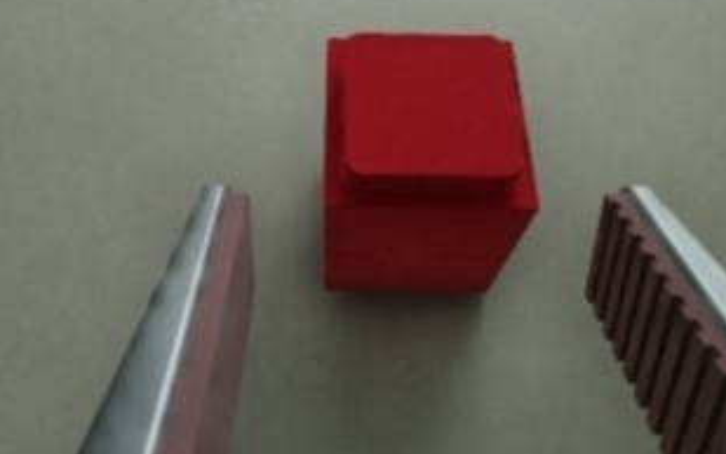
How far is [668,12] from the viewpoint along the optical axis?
166 millimetres

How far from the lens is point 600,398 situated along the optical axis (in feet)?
0.431

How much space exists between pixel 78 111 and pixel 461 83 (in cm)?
9.2

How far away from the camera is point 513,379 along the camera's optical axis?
13.2 centimetres

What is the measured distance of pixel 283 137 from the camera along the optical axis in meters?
0.149

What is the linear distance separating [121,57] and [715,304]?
0.433 ft

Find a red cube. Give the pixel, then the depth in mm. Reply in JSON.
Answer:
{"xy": [445, 189], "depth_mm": 100}

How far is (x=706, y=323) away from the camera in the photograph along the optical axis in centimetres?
8.2

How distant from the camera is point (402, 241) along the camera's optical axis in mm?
111

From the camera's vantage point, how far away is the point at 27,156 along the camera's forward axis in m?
0.144

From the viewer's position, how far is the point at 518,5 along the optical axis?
16.5 cm

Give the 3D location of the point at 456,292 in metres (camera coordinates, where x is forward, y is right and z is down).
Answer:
(0.137, 0.018, 0.011)

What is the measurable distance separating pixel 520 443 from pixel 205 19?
115 mm

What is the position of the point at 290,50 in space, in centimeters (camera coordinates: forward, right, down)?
(15.7, -1.8, -4.4)
